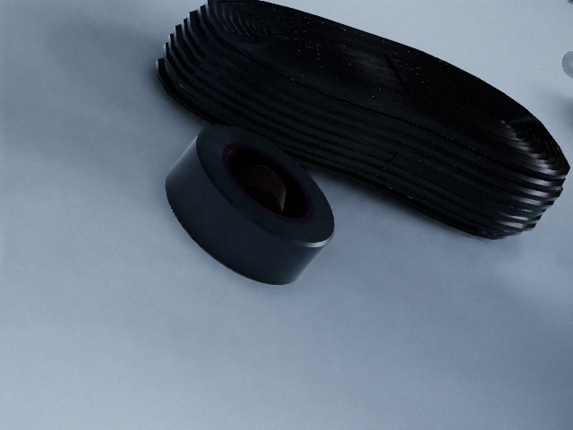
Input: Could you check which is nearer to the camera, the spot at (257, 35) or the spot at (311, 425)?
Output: the spot at (311, 425)
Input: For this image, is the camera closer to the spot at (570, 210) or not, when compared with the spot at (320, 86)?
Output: no
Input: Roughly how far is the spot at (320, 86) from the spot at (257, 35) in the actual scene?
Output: 2.3 cm
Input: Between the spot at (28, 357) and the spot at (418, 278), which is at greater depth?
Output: the spot at (418, 278)
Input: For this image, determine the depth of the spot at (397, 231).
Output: 50.3 cm
